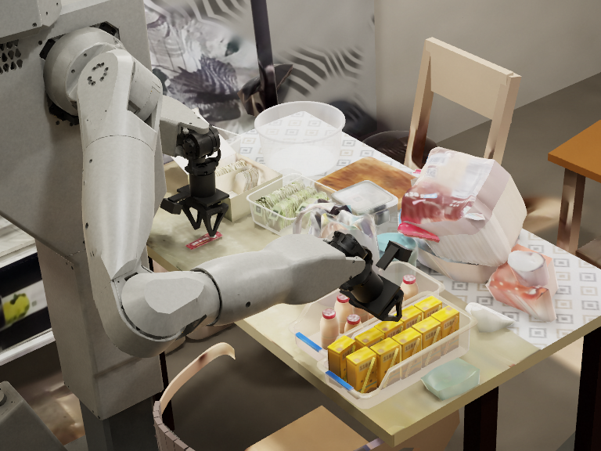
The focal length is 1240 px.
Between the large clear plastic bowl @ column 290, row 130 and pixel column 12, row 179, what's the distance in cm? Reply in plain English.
Straight-line distance, the large clear plastic bowl @ column 290, row 130 to pixel column 12, row 179: 109 cm.
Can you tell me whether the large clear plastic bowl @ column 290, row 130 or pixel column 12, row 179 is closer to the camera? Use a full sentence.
The nearer to the camera, of the large clear plastic bowl @ column 290, row 130 and pixel column 12, row 179, is pixel column 12, row 179.
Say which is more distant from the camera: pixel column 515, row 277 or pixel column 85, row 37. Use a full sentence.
Comparing pixel column 85, row 37 and pixel column 515, row 277, the more distant object is pixel column 515, row 277.
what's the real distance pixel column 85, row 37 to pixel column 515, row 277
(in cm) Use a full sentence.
The vector from pixel column 85, row 37 to pixel column 515, row 277 has a length of 97 cm.
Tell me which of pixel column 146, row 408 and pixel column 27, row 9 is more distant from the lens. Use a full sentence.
Between pixel column 146, row 408 and pixel column 27, row 9, the more distant from the lens is pixel column 146, row 408.
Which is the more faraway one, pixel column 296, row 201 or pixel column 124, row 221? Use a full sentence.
For pixel column 296, row 201 versus pixel column 124, row 221, the deeper object is pixel column 296, row 201.
